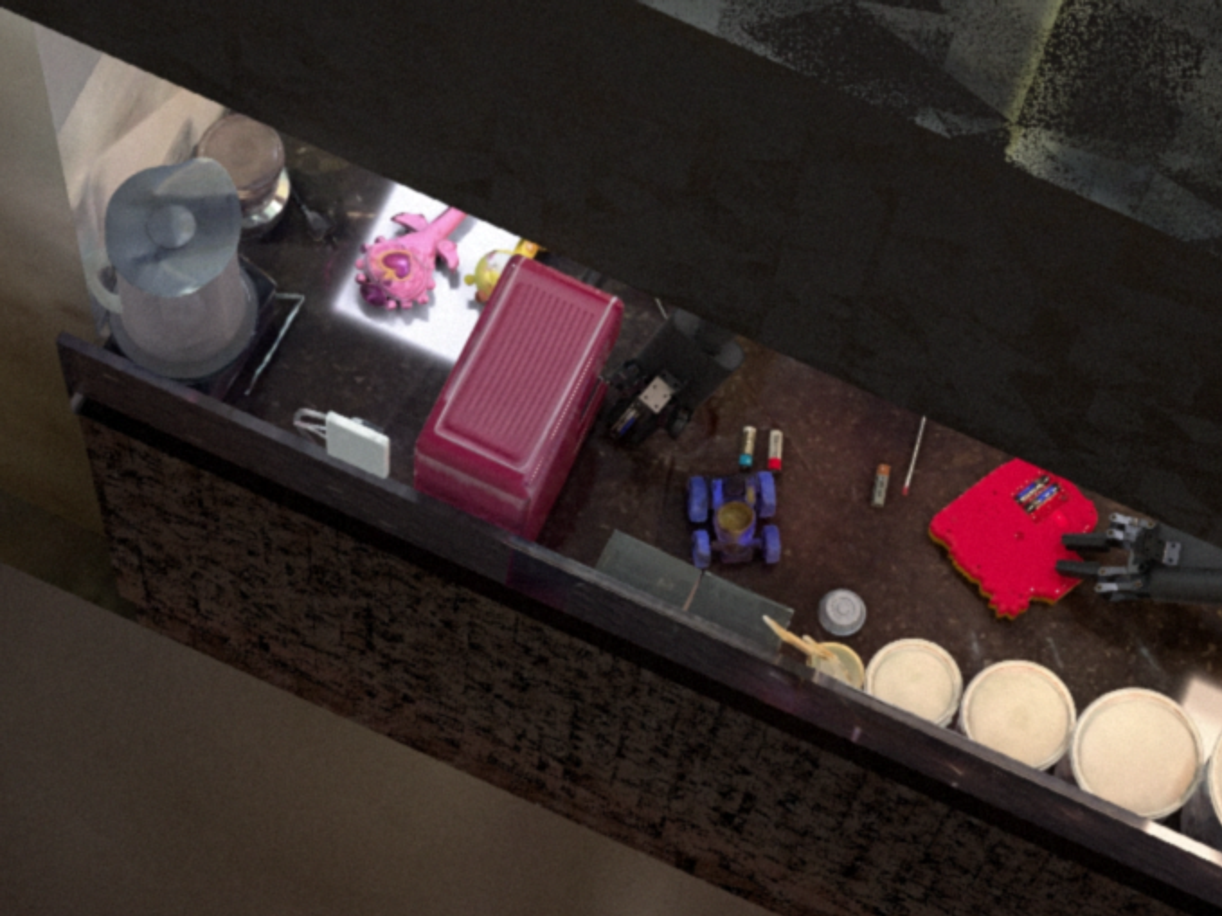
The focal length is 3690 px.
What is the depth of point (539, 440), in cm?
398.7
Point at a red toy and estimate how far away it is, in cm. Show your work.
Pixel: (1015, 569)
Endpoints: (968, 581), (1078, 491)
Apparent span = √((1078 − 968)² + (581 − 491)²) = 142 px
True span ≈ 17.0 cm
Distance = focal length × true span / apparent span = 3690 × 17.0 / 142 = 441.8 cm
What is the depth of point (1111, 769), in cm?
409.0
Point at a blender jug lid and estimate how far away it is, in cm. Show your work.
Pixel: (198, 229)
Endpoints: (104, 244), (240, 216)
Apparent span = √((240 − 104)² + (244 − 216)²) = 139 px
True span ≈ 14.7 cm
Distance = focal length × true span / apparent span = 3690 × 14.7 / 139 = 390.2 cm
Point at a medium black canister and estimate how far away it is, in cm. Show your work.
Pixel: (1129, 742)
Endpoints: (1077, 721), (1200, 777)
Apparent span = √((1200 − 1077)² + (777 − 721)²) = 135 px
True span ≈ 15.0 cm
Distance = focal length × true span / apparent span = 3690 × 15.0 / 135 = 410.0 cm
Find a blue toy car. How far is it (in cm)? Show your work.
Pixel: (738, 502)
Endpoints: (730, 473), (735, 561)
Apparent span = √((735 − 730)² + (561 − 473)²) = 88 px
True span ≈ 10.2 cm
Distance = focal length × true span / apparent span = 3690 × 10.2 / 88 = 427.7 cm
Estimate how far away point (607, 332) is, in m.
4.03
